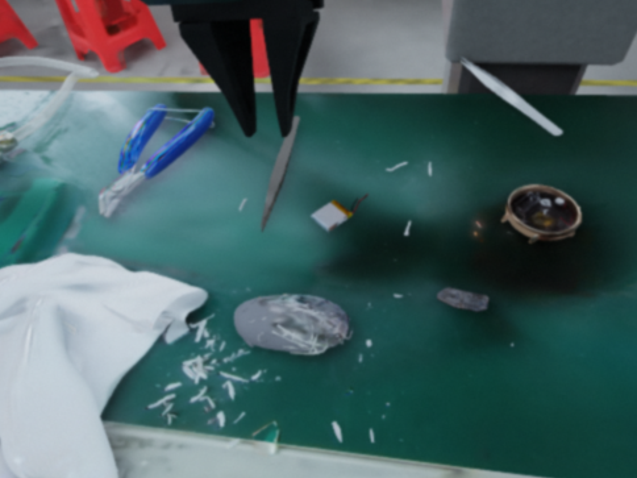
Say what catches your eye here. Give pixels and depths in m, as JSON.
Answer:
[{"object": "round watch case", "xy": [533, 219], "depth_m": 0.270}, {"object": "white cloth", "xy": [49, 345], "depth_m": 0.227}, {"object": "grey tweezers", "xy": [279, 178], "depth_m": 0.310}, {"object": "blue side cutters", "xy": [128, 157], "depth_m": 0.330}, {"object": "steel tweezers", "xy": [521, 103], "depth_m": 0.349}, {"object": "silver battery", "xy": [337, 216], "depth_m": 0.284}]

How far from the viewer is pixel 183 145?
0.340m

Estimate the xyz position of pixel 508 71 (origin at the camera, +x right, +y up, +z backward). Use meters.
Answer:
(0.196, 0.173, -0.423)

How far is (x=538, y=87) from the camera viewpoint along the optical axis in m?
0.431

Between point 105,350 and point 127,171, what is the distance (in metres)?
0.144

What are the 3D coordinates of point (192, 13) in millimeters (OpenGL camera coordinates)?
(-67, 121, -223)

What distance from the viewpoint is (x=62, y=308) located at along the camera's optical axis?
0.248 metres

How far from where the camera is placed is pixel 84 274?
265 mm

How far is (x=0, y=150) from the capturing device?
353 millimetres

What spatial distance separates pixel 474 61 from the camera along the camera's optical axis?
0.405m

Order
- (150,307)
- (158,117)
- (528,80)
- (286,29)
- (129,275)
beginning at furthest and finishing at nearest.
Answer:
(528,80)
(158,117)
(129,275)
(150,307)
(286,29)

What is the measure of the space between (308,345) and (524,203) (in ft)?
0.568

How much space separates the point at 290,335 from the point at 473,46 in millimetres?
333

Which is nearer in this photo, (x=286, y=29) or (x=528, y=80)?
(x=286, y=29)

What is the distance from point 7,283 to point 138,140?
0.144m

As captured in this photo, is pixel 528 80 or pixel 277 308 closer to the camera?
pixel 277 308

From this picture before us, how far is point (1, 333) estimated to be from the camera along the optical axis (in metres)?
0.249

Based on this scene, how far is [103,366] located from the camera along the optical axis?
0.757 ft
